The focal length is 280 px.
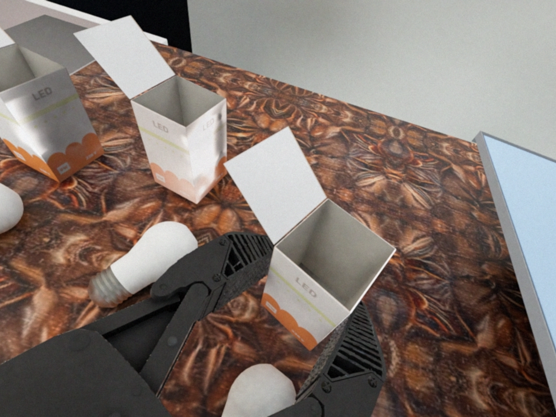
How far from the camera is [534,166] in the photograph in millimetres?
237

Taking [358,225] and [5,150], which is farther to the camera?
[5,150]

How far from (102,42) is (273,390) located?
250mm

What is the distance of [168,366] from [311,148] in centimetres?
28.5

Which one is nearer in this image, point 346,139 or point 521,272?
point 521,272

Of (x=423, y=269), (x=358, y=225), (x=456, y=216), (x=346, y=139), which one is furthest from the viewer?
(x=346, y=139)

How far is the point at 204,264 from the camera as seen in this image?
140 millimetres

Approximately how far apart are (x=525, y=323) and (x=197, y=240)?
29.9cm

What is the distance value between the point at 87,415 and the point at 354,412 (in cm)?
9.2

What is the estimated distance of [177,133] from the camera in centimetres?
20.8

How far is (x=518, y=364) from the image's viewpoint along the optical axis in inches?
8.55

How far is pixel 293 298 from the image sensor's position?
0.17 metres

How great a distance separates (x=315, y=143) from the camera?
349mm

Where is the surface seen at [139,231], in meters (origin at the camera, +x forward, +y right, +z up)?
(0.244, -0.117, -0.019)

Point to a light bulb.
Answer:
(133, 276)

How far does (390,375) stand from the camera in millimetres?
201

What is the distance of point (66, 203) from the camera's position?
0.824 feet

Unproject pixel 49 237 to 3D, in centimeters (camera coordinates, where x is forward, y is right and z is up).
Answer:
(23.1, -17.9, -2.3)
